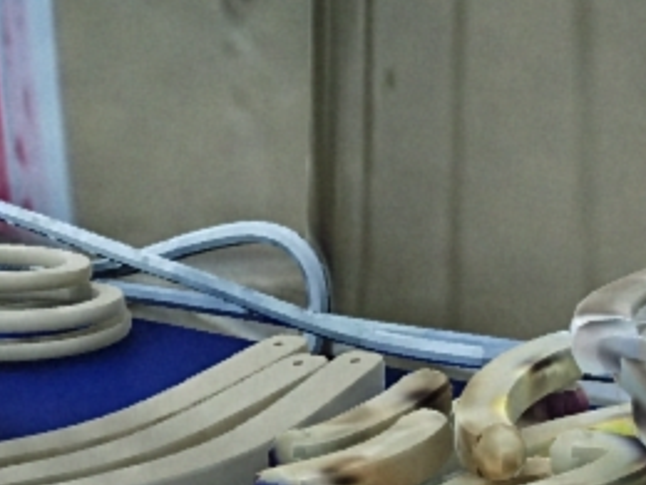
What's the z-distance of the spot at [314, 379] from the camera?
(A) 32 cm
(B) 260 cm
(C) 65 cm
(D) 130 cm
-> C
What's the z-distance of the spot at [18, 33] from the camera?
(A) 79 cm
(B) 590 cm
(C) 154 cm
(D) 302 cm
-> A
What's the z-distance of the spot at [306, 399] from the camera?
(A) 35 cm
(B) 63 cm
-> B
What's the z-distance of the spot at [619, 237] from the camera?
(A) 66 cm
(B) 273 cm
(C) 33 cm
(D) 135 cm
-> A
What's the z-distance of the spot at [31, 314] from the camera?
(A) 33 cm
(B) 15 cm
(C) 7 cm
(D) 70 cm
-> D
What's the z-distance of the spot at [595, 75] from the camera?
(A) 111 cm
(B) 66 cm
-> B
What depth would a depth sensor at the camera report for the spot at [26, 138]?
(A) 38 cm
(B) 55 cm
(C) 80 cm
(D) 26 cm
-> C
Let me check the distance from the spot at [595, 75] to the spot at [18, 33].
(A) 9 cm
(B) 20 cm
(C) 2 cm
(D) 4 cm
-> B
